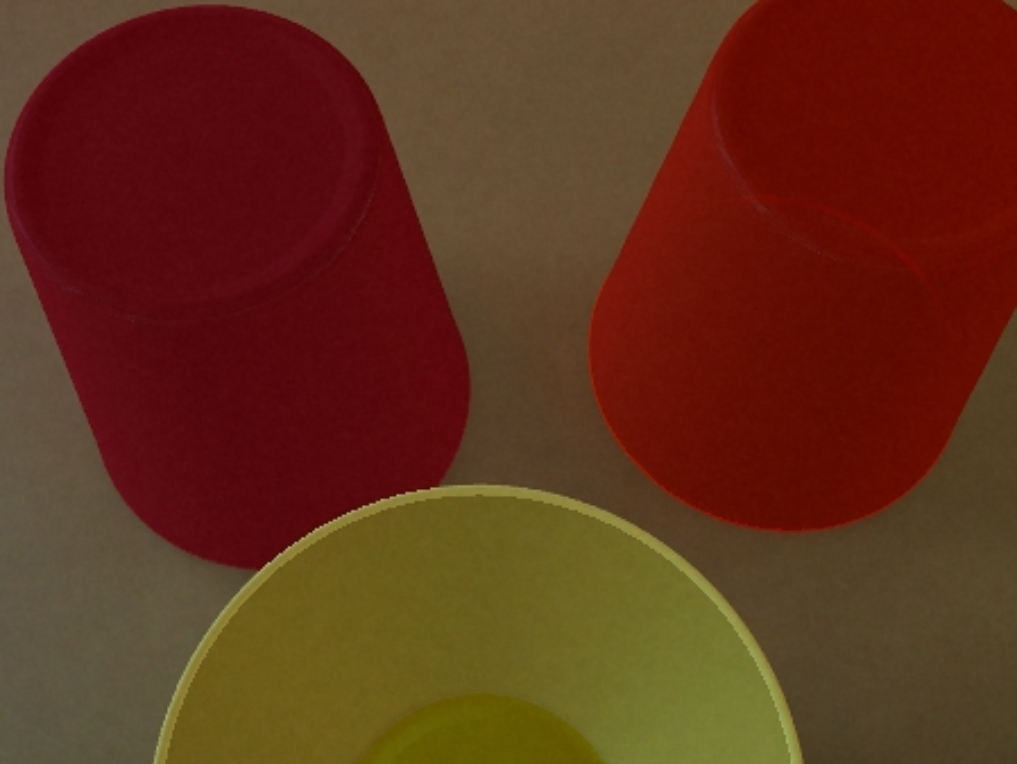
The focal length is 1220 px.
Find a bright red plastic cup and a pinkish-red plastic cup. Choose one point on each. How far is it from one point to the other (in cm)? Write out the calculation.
Bright red plastic cup: at (771, 227), depth ~ 16.9 cm
Pinkish-red plastic cup: at (257, 366), depth ~ 17.4 cm
Offset across the image ~ 7.5 cm
Depth offset = 17.4 - 16.9 = 0.5 cm
Total distance = sqrt(offset across the image**2 + depth offset**2) = sqrt(7.5**2 + 0.5**2) = 7.5 cm
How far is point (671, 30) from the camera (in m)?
0.282
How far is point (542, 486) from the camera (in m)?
0.241
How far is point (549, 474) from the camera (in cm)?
24.2
